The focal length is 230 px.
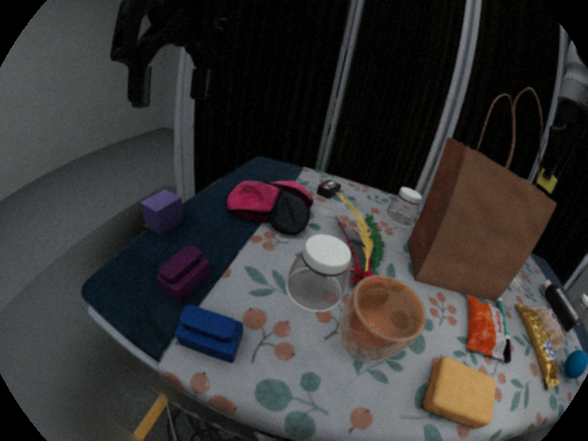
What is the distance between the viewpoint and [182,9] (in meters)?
0.123

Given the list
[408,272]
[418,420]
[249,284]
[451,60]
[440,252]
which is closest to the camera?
[418,420]

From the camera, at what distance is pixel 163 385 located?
61.9 centimetres

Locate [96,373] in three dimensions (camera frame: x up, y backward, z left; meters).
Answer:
(-0.629, -0.532, 0.810)

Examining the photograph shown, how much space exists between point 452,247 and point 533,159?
28.59 inches

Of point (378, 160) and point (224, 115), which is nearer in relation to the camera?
point (224, 115)

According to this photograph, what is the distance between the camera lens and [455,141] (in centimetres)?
30.0

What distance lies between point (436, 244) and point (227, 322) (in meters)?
0.304

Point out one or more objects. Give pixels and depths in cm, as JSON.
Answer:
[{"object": "yellow sponge", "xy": [452, 399], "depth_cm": 14.3}, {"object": "purple toy brick", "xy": [192, 268], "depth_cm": 24.8}, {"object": "purple cube", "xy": [157, 213], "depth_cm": 29.2}, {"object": "brown paper bag", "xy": [460, 226], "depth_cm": 27.7}, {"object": "amber clear cup", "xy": [388, 327], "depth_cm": 22.1}, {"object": "blue toy brick", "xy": [193, 325], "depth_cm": 18.0}]

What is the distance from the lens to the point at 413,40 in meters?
0.502

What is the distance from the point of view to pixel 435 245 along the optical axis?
0.983 feet

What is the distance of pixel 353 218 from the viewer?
463 mm

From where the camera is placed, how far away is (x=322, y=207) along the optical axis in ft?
1.569

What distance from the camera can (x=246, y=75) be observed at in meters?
0.563

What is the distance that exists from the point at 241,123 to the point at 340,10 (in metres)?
0.496

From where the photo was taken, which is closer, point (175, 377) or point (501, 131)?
point (175, 377)

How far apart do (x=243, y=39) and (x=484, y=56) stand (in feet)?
2.627

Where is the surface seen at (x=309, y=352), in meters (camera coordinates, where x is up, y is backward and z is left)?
(-0.139, -0.214, -0.016)
